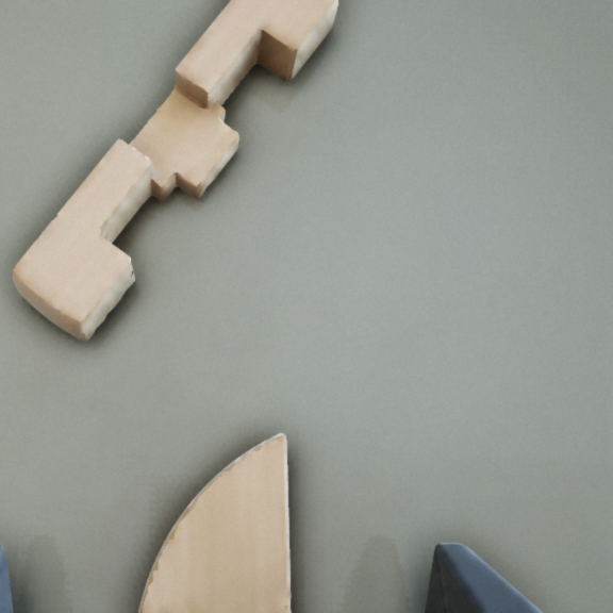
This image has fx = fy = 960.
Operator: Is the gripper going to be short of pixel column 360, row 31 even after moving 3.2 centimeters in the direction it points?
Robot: Yes.
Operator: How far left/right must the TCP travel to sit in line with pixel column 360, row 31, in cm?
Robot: From here, 2.1 centimeters to the right.
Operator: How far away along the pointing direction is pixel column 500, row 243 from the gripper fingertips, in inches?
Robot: 1.6 inches more.
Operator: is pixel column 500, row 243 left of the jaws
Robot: No.
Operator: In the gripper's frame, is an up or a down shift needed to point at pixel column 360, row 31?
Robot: It's up.
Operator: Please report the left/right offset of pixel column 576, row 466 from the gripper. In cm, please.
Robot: It comes to 4.7 centimeters to the right.
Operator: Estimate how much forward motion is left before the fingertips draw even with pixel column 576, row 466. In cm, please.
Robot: Around 2.1 centimeters forward.
